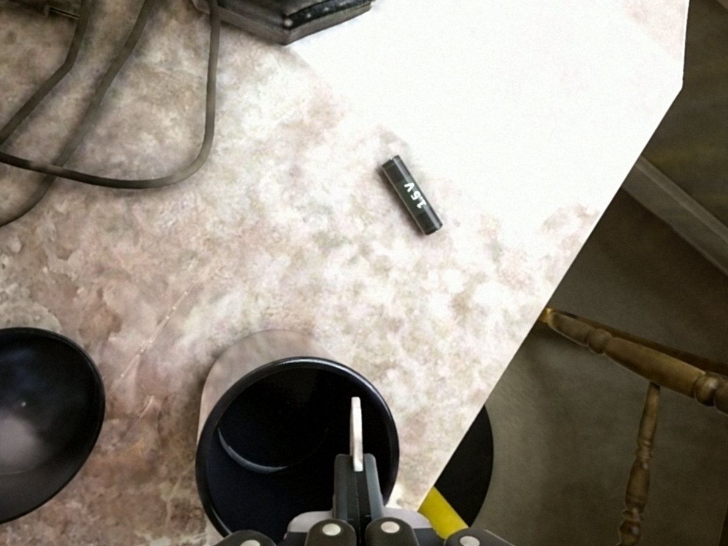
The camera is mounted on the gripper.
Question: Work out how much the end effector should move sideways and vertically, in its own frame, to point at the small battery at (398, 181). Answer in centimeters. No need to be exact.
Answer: 3 centimeters right, then 9 centimeters up

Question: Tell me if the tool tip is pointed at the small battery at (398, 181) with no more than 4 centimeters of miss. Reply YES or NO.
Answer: NO

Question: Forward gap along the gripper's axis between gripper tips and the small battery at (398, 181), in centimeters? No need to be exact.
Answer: 17 centimeters

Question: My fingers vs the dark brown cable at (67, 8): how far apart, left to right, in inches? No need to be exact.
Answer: 6 inches left

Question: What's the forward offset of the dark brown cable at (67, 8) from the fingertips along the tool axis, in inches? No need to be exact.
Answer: 6 inches

